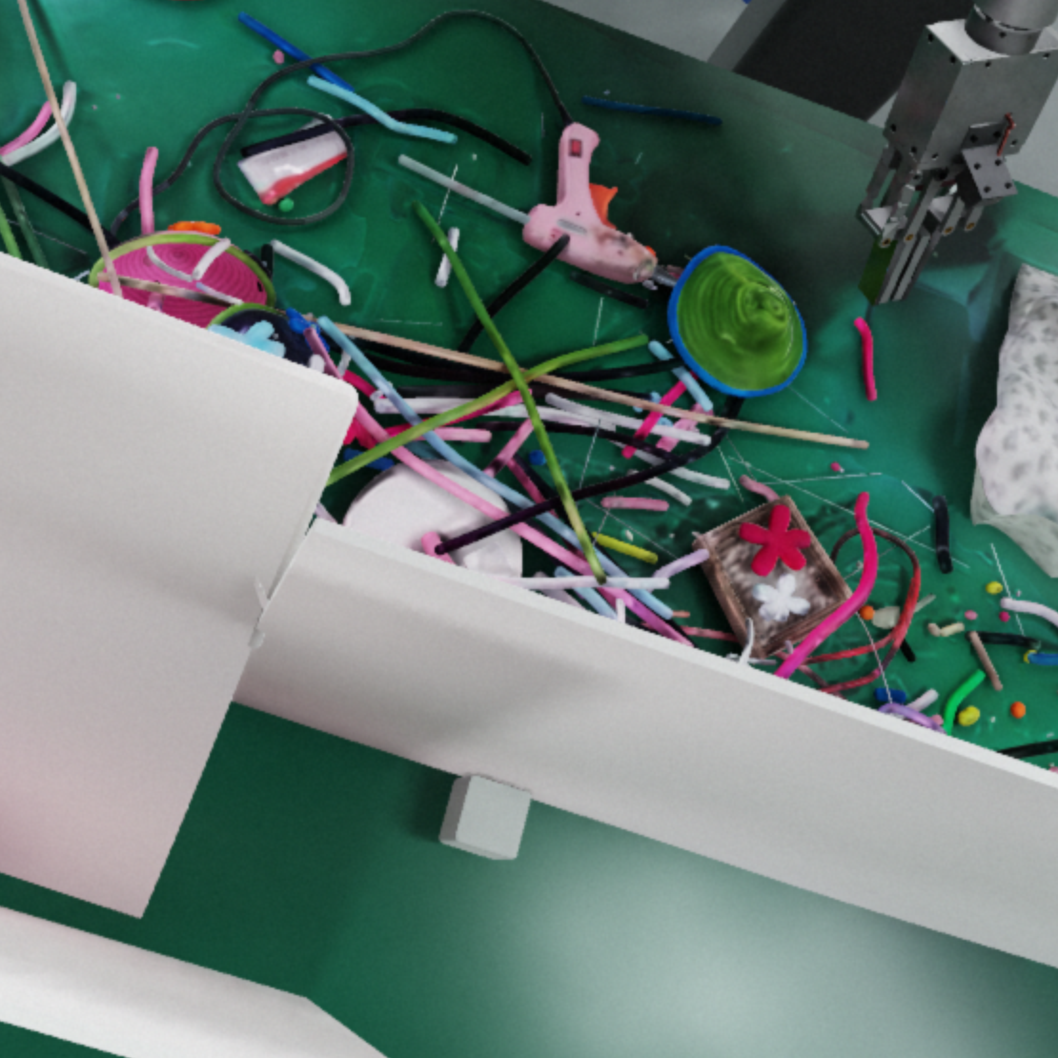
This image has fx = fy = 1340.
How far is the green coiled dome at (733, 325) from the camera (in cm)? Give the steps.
True size ≈ 11.5 cm
Opposite edges: (682, 274), (791, 383)
Size in pixels = √((791 − 682)² + (383 − 274)²) = 154 px
Distance = focal length × true size ÷ size in pixels = 1340 × 11.5 ÷ 154 = 100.1 cm
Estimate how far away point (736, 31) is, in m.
1.59
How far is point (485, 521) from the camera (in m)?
0.88
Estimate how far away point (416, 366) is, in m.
0.92
